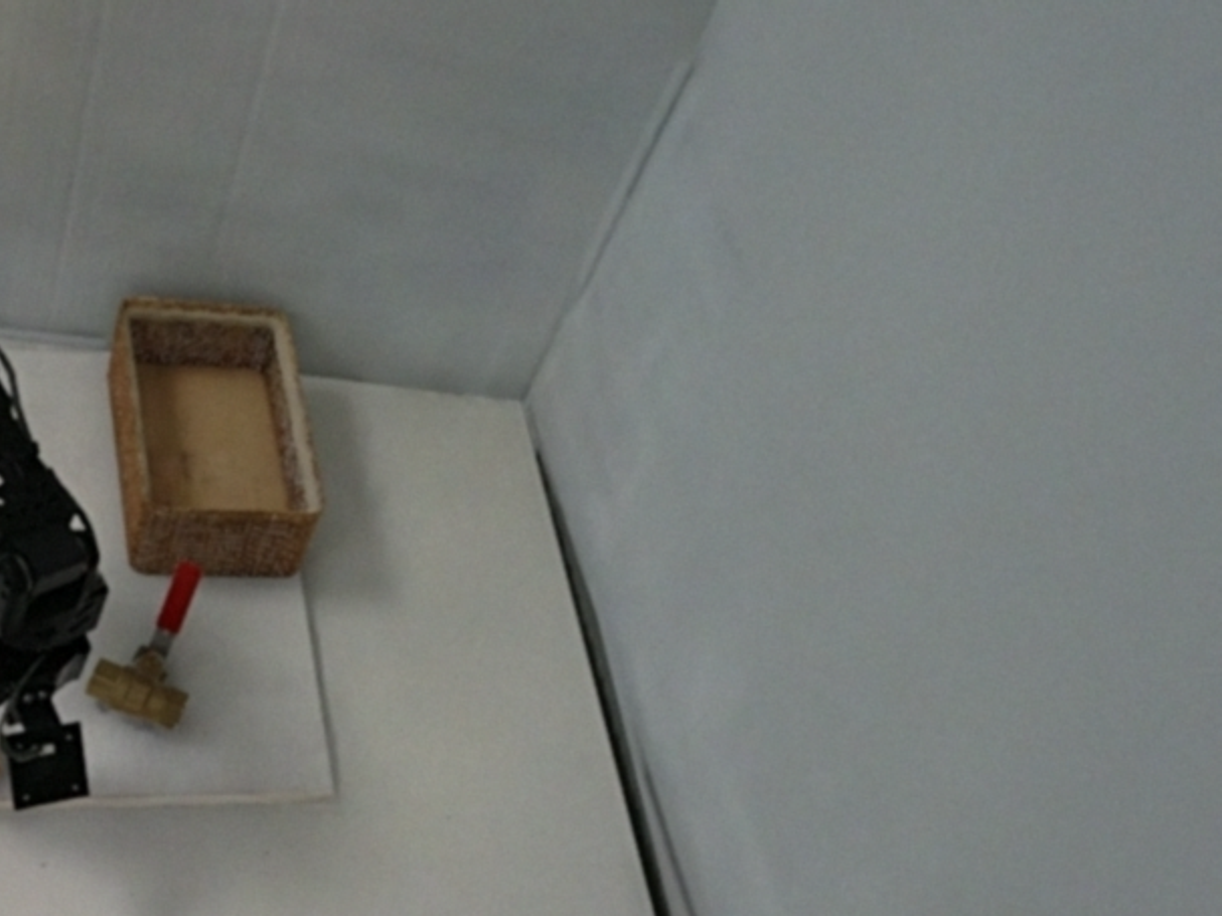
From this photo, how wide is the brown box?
138 millimetres
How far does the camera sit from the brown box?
1291 millimetres
